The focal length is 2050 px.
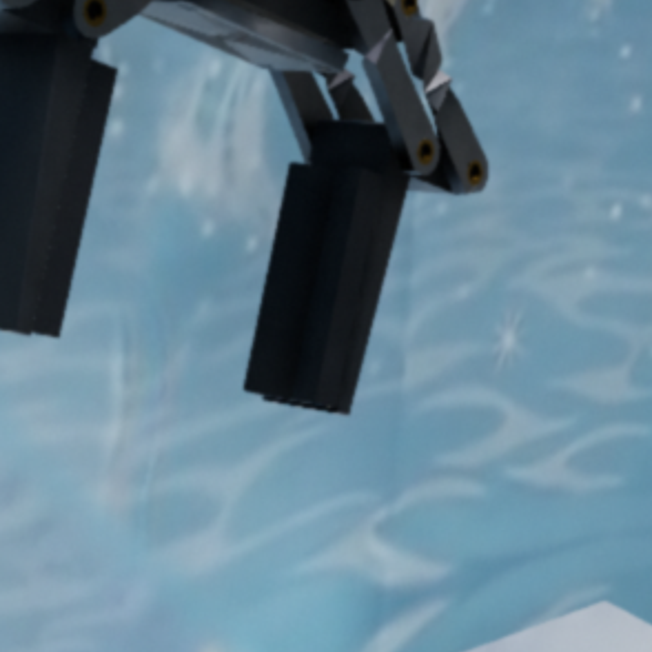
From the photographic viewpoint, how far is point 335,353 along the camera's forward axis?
455 mm

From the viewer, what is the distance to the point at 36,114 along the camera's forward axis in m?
0.383

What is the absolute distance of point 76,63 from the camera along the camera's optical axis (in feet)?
1.265

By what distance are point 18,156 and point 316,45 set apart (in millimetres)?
82

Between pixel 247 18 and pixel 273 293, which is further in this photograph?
pixel 273 293

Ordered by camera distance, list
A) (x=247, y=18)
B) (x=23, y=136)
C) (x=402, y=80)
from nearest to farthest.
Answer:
(x=23, y=136) → (x=247, y=18) → (x=402, y=80)

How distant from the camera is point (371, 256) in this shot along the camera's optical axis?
1.508 ft

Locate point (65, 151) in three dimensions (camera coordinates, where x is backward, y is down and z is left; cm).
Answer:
(-38.6, -3.3, 4.9)

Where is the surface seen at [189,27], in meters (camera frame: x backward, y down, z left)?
(-0.430, -0.063, 0.029)

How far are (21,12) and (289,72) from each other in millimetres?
106

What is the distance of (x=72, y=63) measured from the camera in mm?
385

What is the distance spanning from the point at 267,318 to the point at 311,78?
0.057m

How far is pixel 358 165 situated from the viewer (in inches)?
18.34

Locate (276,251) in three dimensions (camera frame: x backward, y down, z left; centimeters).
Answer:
(-46.6, -1.7, 1.1)

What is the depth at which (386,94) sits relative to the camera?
45.0 centimetres

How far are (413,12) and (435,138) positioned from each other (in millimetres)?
30

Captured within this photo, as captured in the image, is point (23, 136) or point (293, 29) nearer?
point (23, 136)

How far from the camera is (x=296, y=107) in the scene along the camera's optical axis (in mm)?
471

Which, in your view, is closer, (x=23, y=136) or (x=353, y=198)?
(x=23, y=136)

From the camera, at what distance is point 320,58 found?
1.440ft

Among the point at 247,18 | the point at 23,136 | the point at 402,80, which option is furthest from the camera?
the point at 402,80

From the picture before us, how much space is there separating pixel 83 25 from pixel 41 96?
0.016m
